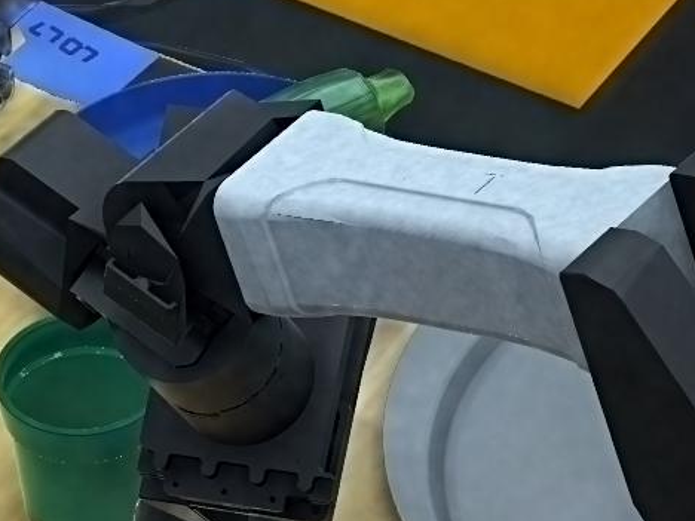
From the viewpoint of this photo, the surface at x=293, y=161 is seven feet away.
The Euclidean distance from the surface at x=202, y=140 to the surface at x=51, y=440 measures one foot.
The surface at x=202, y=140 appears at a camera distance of seven feet.
